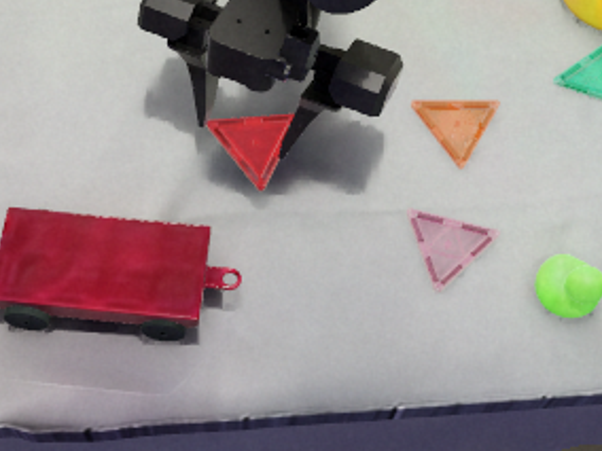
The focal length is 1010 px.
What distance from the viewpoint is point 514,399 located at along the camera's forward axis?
73.1 cm

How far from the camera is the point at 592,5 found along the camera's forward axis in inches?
34.34

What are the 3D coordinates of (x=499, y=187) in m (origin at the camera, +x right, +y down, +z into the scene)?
(0.155, -0.030, 0.813)

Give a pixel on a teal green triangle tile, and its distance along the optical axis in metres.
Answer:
(590,70), 0.865 metres

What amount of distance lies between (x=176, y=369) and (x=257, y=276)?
0.096 m

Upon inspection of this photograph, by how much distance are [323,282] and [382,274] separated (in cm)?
4.6

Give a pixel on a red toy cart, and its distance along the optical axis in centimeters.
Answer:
(85, 250), 72.0 centimeters

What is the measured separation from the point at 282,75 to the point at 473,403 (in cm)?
27.2

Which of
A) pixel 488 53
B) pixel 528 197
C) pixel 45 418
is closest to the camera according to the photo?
pixel 45 418

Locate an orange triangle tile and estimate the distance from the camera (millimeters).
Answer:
[471, 121], 835 millimeters

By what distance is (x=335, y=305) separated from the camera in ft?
2.481

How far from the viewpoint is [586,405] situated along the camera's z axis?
758mm

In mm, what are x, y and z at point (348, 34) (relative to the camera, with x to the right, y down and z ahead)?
(40, -163, 877)

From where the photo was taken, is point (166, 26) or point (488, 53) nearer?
point (166, 26)

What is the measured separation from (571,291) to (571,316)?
2.8 cm

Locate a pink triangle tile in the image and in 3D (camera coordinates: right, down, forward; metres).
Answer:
(458,248), at (0.119, 0.018, 0.779)

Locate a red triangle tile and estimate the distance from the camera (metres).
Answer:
(255, 159), 0.769 metres

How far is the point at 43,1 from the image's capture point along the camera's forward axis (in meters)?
0.877

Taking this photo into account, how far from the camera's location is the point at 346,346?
0.742m

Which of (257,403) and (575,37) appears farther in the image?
(575,37)

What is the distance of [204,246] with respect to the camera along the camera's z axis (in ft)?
2.386

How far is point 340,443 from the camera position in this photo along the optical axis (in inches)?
31.63
